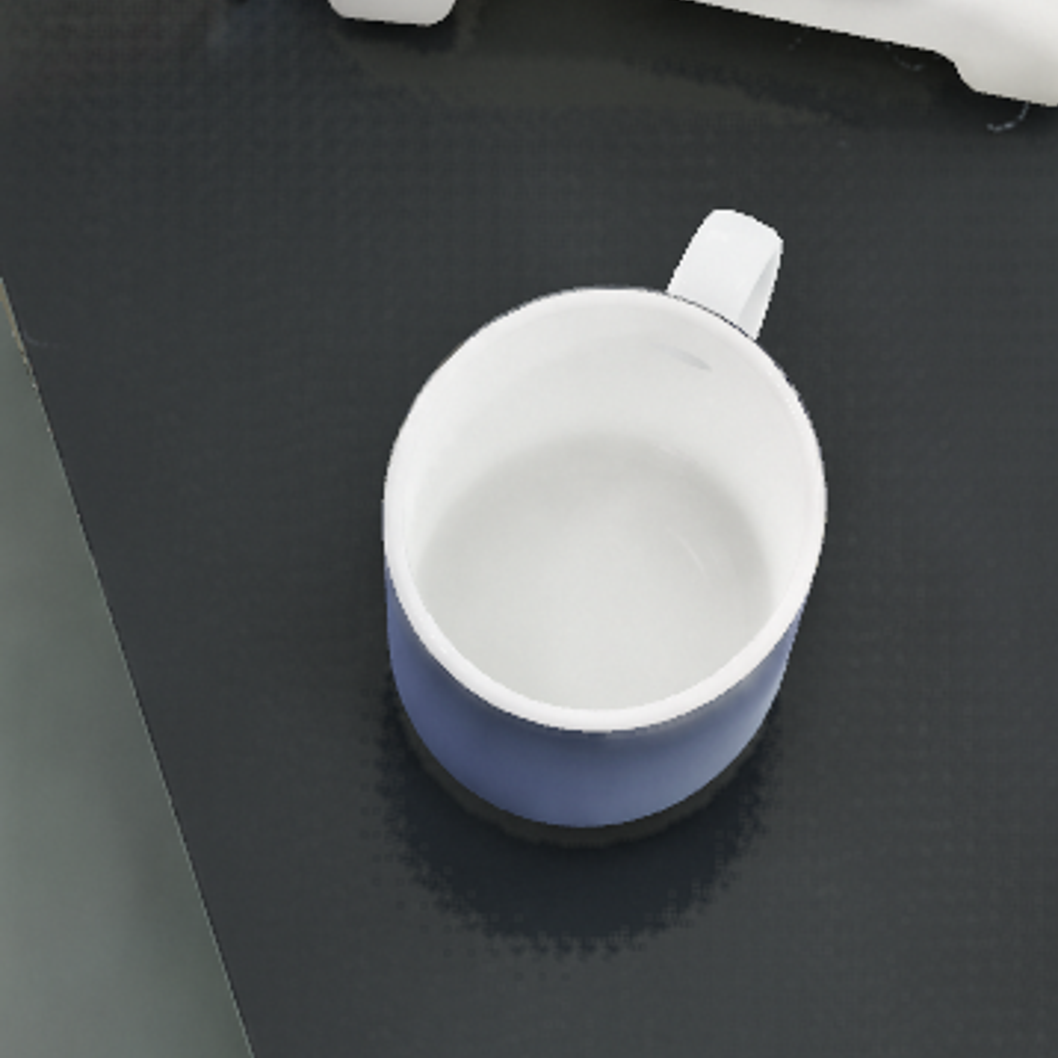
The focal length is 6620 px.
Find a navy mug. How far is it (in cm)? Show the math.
Position in the image: (533, 539)
Opposite edges: (384, 572), (823, 486)
Span in pixels = sqrt((823 - 384)^2 + (572 - 486)^2) = 447 px
Physical span ≈ 7.7 cm
Distance from the camera = focal length * physical span / span in pixels = 6620 * 7.7 / 447 = 114.0 cm
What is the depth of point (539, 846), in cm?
121.7
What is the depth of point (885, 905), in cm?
122.0
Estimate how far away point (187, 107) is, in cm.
124.6
